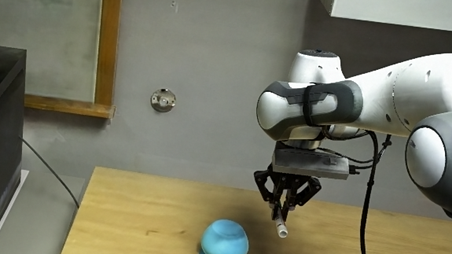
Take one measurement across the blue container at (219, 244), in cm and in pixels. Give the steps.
True size ≈ 9.9 cm
Edges: (201, 241), (248, 250)
Apparent size = √((248 − 201)² + (250 − 241)²) = 48 px
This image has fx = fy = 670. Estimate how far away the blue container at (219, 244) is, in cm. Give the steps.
Depth = focal length × true size ÷ apparent size = 670 × 9.9 ÷ 48 = 138.2 cm
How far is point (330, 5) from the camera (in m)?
1.569
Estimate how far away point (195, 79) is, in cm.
198.0
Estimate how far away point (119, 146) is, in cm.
209.4
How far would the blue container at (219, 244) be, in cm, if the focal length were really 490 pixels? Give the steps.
Depth = focal length × true size ÷ apparent size = 490 × 9.9 ÷ 48 = 101.1 cm
